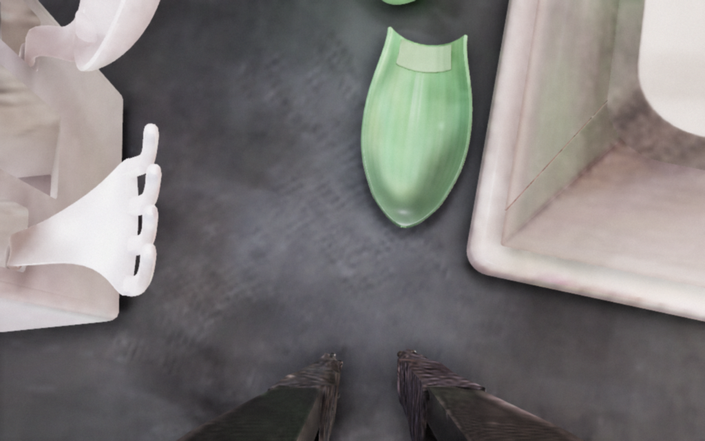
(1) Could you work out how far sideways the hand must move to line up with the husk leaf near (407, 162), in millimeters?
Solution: 12 mm right
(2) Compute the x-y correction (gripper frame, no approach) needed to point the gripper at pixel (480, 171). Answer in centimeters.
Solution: 3.5 cm right, then 4.4 cm up
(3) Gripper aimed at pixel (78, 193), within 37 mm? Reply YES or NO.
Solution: NO
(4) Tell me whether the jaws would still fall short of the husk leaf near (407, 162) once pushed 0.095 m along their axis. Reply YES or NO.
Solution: NO
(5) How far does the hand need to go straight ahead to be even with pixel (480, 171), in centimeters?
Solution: About 3.7 cm
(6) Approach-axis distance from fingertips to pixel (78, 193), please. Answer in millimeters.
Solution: About 6 mm
